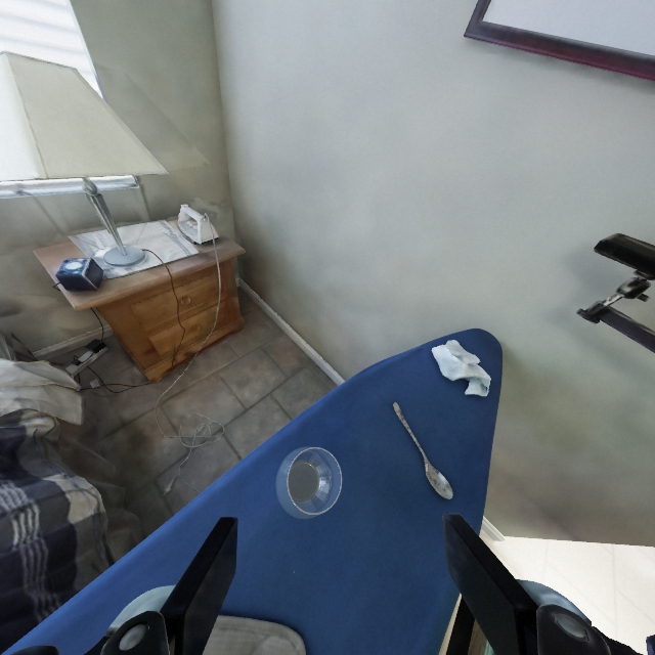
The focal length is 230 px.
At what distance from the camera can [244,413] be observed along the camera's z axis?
125.0 cm

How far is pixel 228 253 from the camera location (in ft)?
3.532

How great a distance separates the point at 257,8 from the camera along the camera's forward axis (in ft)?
2.450

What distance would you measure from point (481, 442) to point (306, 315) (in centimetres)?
107.0

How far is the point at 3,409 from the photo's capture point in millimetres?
570

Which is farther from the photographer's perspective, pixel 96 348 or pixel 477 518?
pixel 96 348

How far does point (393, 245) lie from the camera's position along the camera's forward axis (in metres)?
0.795

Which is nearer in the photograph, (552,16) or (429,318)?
(552,16)

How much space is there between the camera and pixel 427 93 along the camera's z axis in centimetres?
55.6

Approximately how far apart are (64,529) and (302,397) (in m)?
0.973

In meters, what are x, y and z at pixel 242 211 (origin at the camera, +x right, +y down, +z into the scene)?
(-0.514, -0.698, 1.359)

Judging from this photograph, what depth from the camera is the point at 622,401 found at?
1.857ft

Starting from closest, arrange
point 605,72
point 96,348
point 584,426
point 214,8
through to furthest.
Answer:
point 605,72, point 584,426, point 214,8, point 96,348

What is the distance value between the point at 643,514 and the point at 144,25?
2.209 metres

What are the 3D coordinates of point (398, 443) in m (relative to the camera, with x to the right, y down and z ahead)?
(0.137, 0.224, 0.436)

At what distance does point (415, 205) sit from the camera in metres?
0.689

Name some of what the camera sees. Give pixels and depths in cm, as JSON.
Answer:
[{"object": "dark blue alarm clock", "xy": [70, 271], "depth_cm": 73.1}, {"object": "drawer", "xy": [164, 302], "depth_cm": 101.4}, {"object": "spoon", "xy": [437, 484], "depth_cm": 40.4}, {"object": "clear stemless glass", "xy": [306, 472], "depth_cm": 36.8}, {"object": "table lamp", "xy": [54, 125], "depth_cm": 52.6}, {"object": "white cloth", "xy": [460, 359], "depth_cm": 52.9}]

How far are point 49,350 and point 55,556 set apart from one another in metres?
1.203
